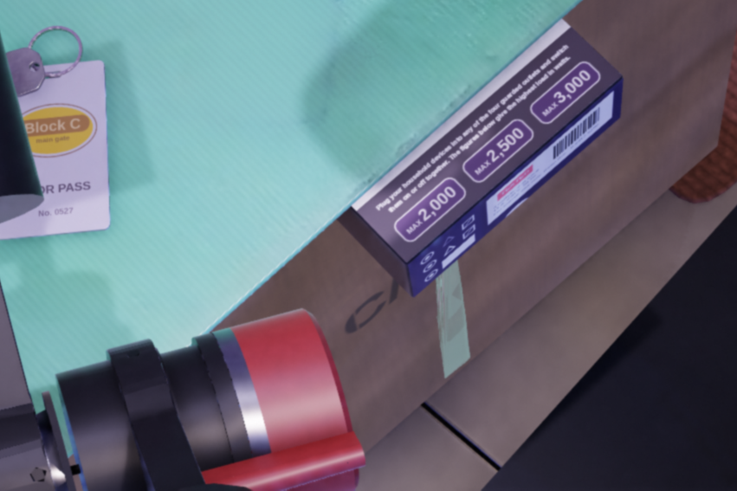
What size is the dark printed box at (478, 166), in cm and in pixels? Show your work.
Physical size ~ 14.2 cm
Edges: (375, 259), (603, 57)
Apparent size = sqrt((603 - 375)**2 + (259 - 57)**2) = 305 px
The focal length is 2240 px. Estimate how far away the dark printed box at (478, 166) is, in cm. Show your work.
Distance from the camera = focal length * physical size / apparent size = 2240 * 14.2 / 305 = 104.3 cm
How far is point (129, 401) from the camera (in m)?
0.692
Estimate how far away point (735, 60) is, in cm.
169.7
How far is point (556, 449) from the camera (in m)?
1.294
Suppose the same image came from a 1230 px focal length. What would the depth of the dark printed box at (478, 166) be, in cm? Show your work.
Distance from the camera = focal length * physical size / apparent size = 1230 * 14.2 / 305 = 57.3 cm
